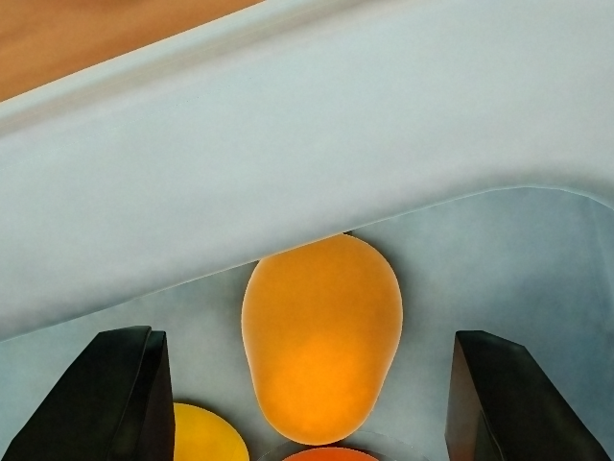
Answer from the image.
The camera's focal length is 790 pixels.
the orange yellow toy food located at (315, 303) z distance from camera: 0.141 m
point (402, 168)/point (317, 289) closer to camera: Point (402, 168)
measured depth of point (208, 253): 0.099 m
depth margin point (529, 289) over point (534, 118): 0.073 m
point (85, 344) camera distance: 0.171 m
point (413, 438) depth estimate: 0.182 m
